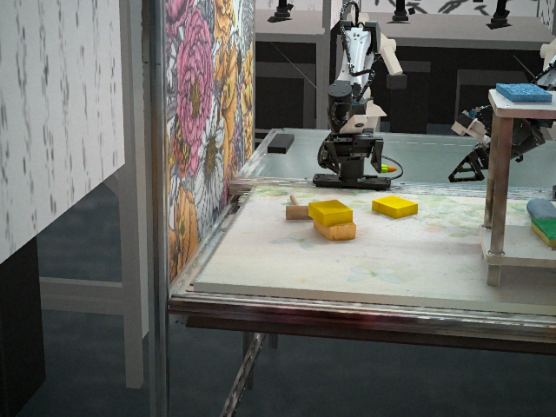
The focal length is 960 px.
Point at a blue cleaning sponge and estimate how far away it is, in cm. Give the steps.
Pixel: (524, 90)
Edges: (498, 92), (548, 92)
Size in the image = 548 - 498 = 50 px
Actual size ≈ 9.6 cm
Distance from the camera = focal length * actual size / size in the image = 960 * 9.6 / 50 = 184.3 cm
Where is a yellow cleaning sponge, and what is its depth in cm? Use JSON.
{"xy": [330, 208], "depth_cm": 209.7}
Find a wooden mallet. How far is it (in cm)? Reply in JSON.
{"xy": [293, 211], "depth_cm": 219.0}
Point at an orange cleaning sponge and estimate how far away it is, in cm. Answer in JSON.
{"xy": [338, 234], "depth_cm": 206.7}
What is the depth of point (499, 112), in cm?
172.4
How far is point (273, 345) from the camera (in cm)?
334.9
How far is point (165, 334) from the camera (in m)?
1.810
